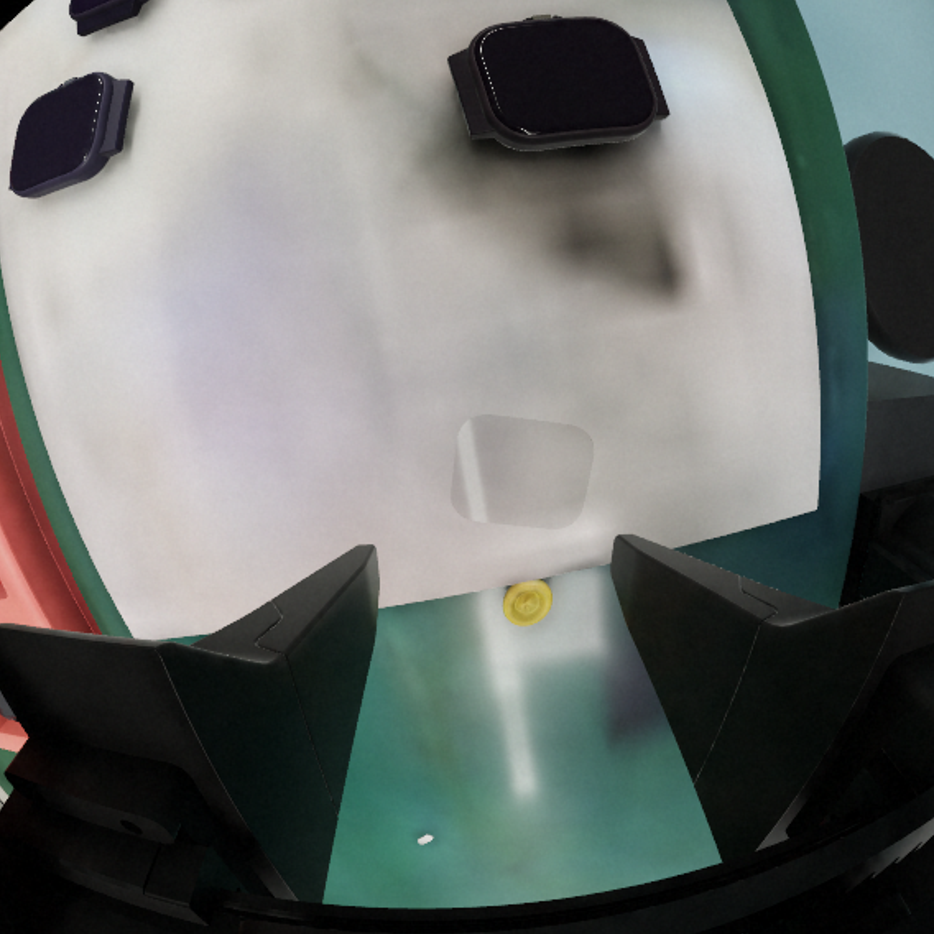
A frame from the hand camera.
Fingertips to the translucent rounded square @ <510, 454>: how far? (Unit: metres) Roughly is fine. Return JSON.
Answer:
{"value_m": 0.05}
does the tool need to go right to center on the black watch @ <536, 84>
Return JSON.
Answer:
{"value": true}
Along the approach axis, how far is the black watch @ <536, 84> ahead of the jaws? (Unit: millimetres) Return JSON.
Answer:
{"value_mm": 35}
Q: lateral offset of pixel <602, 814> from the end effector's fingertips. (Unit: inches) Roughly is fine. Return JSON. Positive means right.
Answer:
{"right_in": 3}
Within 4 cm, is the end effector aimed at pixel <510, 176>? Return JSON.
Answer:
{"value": false}
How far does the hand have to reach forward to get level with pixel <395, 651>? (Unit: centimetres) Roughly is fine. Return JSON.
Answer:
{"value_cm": 6}
